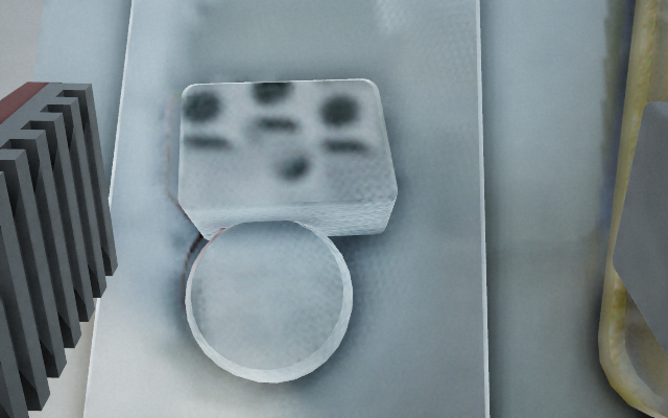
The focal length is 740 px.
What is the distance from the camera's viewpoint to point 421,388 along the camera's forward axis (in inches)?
4.55

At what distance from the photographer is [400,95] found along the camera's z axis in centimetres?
12.8

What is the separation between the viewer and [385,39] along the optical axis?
0.130 m

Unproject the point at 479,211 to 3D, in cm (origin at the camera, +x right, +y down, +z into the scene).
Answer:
(2.4, 0.0, 12.3)

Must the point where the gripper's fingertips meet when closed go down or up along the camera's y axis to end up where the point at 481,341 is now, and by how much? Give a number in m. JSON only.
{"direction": "down", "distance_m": 0.024}

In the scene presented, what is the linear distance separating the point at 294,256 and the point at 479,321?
0.033 meters

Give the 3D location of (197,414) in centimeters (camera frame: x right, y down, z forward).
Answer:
(-2.1, 3.1, 11.4)

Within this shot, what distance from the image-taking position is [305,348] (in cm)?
10.5

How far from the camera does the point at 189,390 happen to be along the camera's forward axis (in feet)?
0.378

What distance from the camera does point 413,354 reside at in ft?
0.383

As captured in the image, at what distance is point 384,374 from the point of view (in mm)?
116

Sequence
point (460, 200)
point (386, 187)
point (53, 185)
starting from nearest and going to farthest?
point (53, 185) < point (386, 187) < point (460, 200)

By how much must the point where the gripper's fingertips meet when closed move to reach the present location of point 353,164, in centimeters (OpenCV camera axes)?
(0.0, -0.3, 2.8)

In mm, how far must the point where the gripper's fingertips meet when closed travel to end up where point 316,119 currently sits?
32

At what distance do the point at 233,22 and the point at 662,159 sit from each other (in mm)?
85

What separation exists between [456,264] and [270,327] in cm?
3.4

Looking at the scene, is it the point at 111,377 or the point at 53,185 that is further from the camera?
the point at 111,377

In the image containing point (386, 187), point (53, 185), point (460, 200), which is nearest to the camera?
point (53, 185)

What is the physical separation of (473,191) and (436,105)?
1.6 cm

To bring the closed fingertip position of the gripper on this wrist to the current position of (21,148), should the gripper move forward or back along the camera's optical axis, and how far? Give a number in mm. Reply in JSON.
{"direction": "back", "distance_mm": 17}

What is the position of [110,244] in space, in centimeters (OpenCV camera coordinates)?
(-2.3, 0.4, 7.6)

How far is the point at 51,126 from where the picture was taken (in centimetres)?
6.1

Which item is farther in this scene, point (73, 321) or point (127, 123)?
point (127, 123)

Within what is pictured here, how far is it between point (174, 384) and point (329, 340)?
2.7 centimetres

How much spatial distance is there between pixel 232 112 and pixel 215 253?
0.020 metres

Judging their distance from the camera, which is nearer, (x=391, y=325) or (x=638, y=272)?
(x=638, y=272)

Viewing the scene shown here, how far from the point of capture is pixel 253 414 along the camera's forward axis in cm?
11.4
